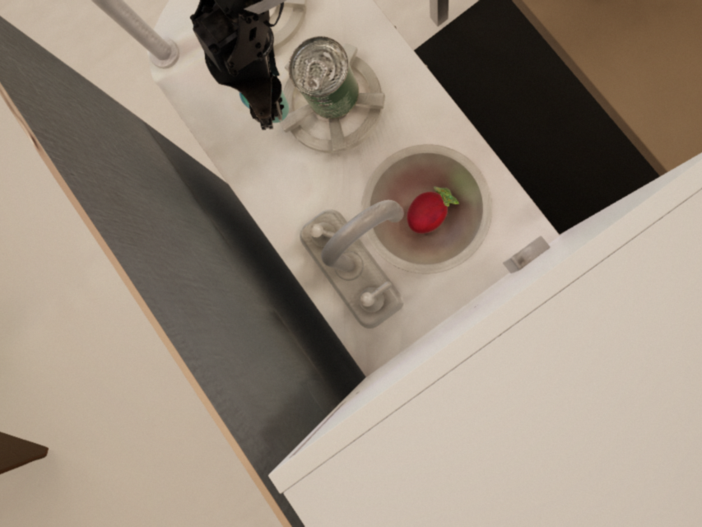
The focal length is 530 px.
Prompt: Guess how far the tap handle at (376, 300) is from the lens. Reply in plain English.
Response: The estimated depth of the tap handle at (376, 300) from the camera is 620 mm.

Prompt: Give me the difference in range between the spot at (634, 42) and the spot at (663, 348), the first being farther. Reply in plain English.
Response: Behind the spot at (663, 348), at a greater camera distance, sits the spot at (634, 42), by 280 mm.

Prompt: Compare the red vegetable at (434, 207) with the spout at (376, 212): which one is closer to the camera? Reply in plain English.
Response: Between the red vegetable at (434, 207) and the spout at (376, 212), the one closer to the camera is the spout.

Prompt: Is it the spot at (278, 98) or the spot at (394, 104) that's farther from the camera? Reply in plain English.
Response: Between the spot at (278, 98) and the spot at (394, 104), the greater distance from the camera belongs to the spot at (394, 104).

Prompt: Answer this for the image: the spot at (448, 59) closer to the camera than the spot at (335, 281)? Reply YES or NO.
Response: NO

